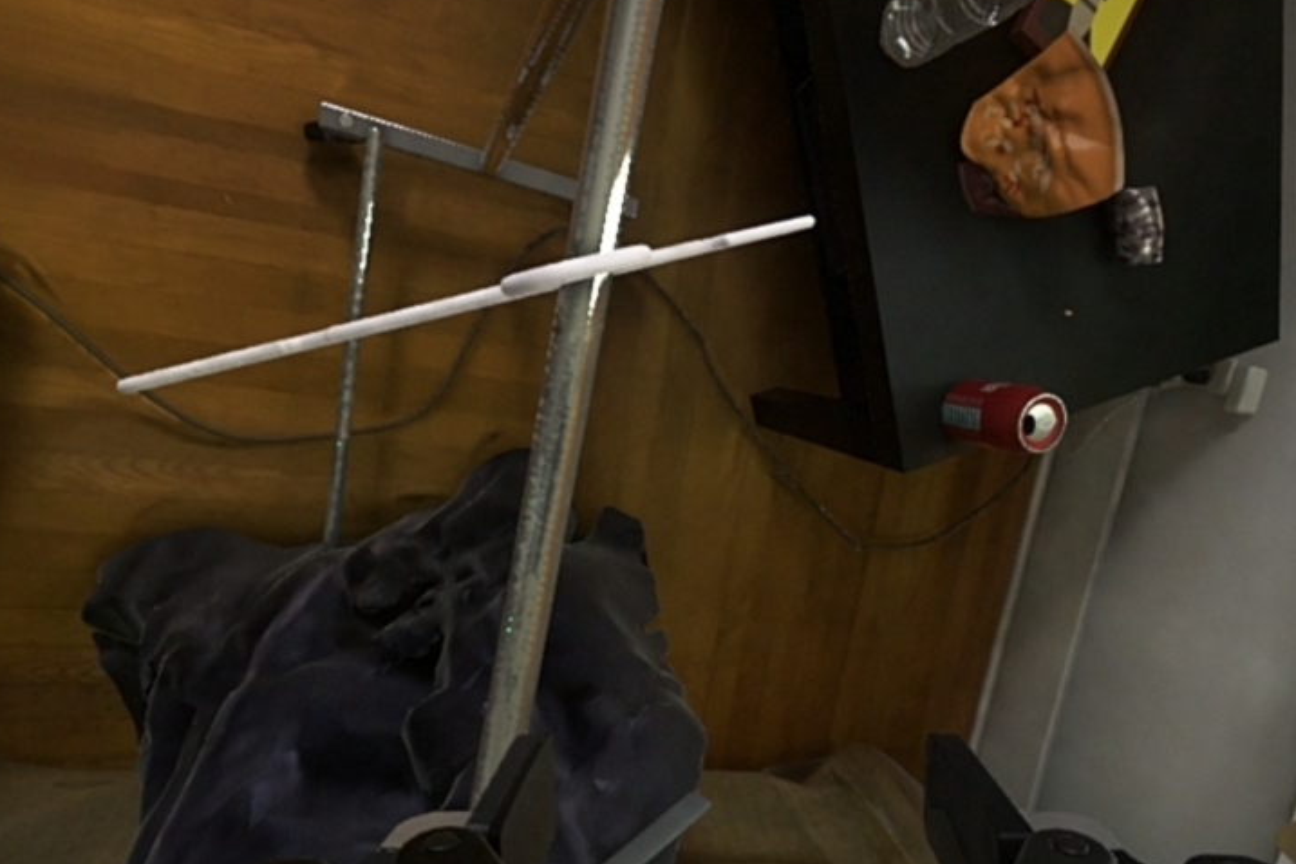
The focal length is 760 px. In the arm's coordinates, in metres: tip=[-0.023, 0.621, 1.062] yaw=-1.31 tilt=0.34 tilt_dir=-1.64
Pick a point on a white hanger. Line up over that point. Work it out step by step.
White hanger: at (579, 270)
Where the gripper would land: (484, 386)
Gap right in the image ≈ -0.007 m (measured in the arm's xy plane; from this camera angle, the point appears right of the landing spot)
Gap up in the image ≈ 0.105 m
Image right, in the arm's axes = (cos(yaw), sin(yaw)) = (cos(-1.31), sin(-1.31)) = (0.258, -0.966)
Image up, in the arm's axes = (-sin(yaw), cos(yaw)) = (0.966, 0.258)
Move = gap right × image right + gap up × image up = -0.007 × (0.258, -0.966) + 0.105 × (0.966, 0.258) = (0.100, 0.034) m
Target = tip + move = (-0.023, 0.621) + (0.100, 0.034) = (0.077, 0.655) m
Distance to move = √(0.100² + 0.034²) = 0.106 m
Lined up already (within 0.02 m)? 0.106 ≥ 0.02, so no
